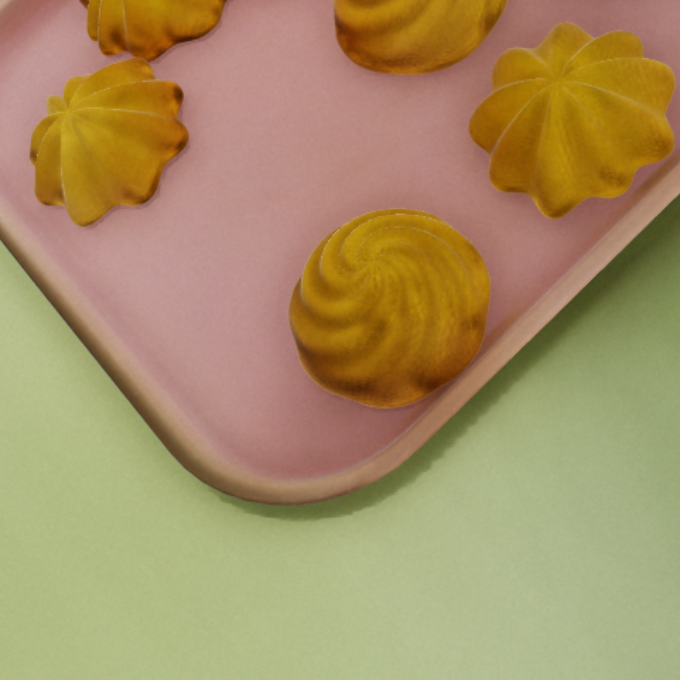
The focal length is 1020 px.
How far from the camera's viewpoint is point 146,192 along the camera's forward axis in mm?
239

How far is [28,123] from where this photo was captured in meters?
0.263

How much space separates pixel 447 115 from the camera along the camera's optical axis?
22.5 centimetres

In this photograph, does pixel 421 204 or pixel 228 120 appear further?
pixel 228 120

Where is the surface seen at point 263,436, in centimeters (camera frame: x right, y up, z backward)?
(-1.6, -2.0, -21.2)

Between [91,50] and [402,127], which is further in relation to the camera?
[91,50]

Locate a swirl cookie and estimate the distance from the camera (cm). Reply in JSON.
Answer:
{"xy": [413, 337], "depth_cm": 19.7}

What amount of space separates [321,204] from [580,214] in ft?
0.188

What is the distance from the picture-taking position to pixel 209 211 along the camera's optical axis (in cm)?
23.6

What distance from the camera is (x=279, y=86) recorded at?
24.2cm

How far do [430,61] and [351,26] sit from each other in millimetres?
21

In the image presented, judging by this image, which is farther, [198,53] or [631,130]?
[198,53]

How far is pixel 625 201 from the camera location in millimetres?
204

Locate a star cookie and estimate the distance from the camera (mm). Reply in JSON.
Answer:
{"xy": [95, 151], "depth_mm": 237}

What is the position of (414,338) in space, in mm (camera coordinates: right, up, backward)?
(15, 0, -197)

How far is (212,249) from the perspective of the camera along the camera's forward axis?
0.760ft

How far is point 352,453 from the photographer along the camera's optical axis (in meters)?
0.204

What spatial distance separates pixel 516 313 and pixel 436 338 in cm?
1.9

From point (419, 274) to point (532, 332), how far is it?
2.5 cm
